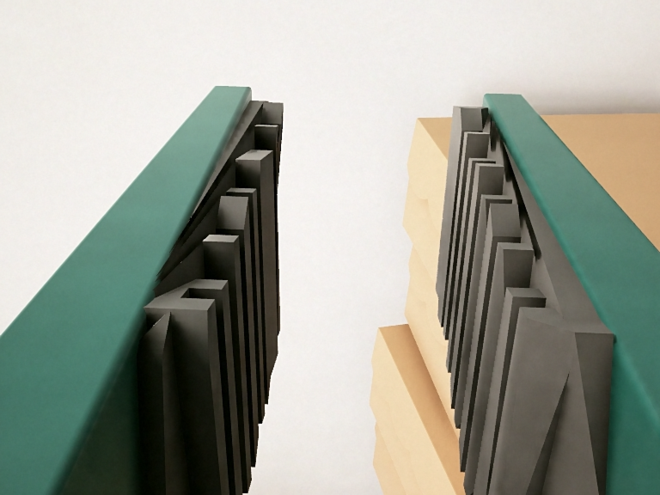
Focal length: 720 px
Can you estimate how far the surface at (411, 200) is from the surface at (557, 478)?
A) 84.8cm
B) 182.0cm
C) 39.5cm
C)
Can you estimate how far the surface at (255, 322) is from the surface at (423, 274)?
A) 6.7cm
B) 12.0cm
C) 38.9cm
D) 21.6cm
C)
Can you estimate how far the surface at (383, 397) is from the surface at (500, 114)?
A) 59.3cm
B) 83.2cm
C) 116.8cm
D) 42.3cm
D)
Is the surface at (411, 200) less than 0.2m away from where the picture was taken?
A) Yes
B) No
B)
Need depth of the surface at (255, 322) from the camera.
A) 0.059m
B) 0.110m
A)
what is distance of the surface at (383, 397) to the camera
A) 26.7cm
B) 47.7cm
B)
